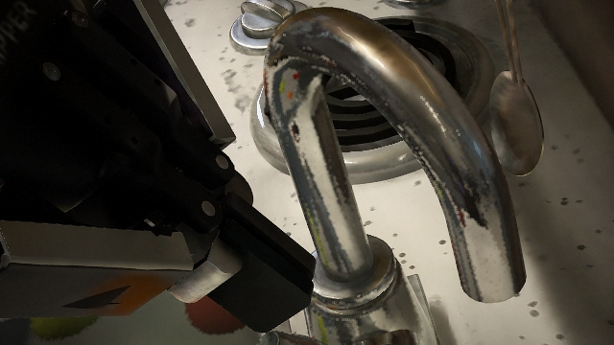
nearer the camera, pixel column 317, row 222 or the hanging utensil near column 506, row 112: pixel column 317, row 222
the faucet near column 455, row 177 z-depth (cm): 28.8
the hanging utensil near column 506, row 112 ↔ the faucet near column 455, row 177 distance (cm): 16.1
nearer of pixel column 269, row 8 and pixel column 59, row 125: pixel column 59, row 125
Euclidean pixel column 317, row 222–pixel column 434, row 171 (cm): 9.5
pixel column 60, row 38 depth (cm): 30.2
